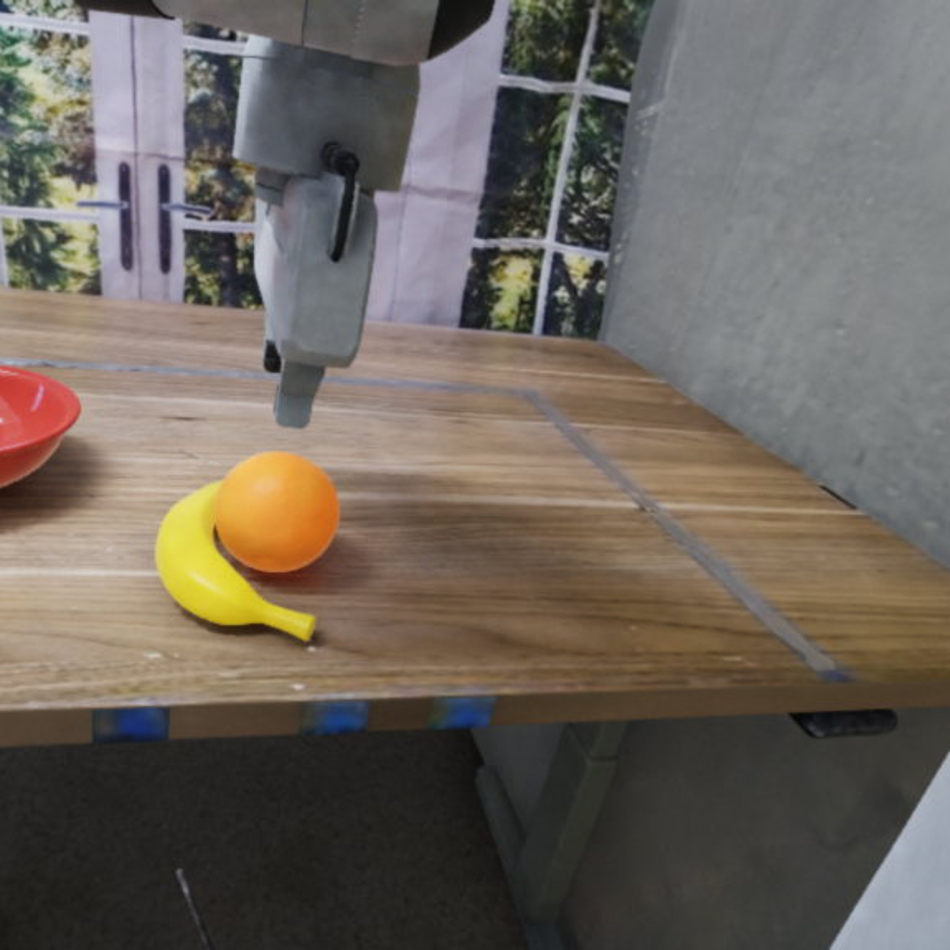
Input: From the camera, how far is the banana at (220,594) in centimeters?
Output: 42.1 centimetres.
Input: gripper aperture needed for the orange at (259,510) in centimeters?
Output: 7.5 centimetres.
